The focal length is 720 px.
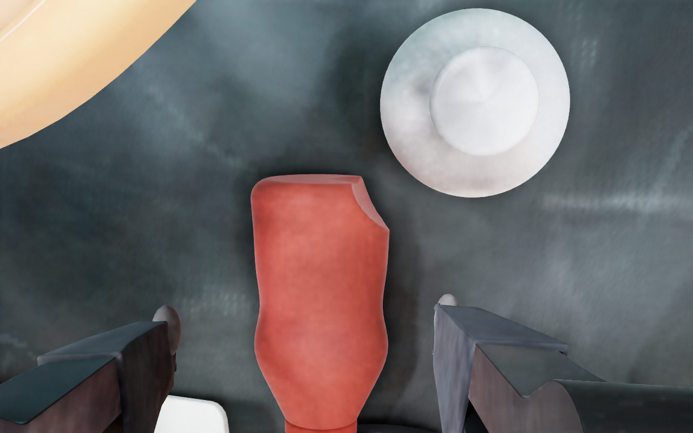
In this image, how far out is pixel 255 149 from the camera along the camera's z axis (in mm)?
177

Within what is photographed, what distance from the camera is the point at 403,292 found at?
0.584 ft

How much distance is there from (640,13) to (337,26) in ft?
0.227

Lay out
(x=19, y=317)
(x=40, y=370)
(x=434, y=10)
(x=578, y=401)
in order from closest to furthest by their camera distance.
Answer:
1. (x=578, y=401)
2. (x=40, y=370)
3. (x=434, y=10)
4. (x=19, y=317)

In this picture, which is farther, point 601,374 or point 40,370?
point 601,374

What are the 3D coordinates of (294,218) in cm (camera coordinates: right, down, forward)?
(-1.1, 0.1, 14.9)

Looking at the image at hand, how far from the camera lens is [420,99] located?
126 mm

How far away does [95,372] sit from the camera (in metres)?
0.101

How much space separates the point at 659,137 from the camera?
0.166 meters

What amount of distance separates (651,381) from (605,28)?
85 mm

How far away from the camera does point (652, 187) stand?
167 millimetres

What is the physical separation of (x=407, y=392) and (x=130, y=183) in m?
0.088

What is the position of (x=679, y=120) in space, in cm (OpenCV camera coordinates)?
(7.6, -2.2, 16.5)

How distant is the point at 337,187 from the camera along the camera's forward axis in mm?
150

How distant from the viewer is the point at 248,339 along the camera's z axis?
185 millimetres

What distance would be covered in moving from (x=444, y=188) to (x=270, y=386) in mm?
62
